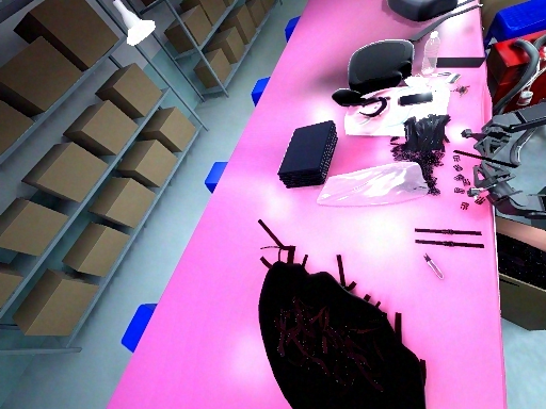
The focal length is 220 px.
Input: the white sheet @ (443, 102) further than 2800 millimetres from cam
Yes or no?
Output: no
Input: Can you tell if the clear plastic bag @ (356, 183) is closer to the camera than the black rounded panel @ (363, 70)? Yes or no?
Output: yes
Input: Is the spot at (483, 138) more in the foreground than the pale cloth @ (380, 127)? Yes or no?
Output: yes
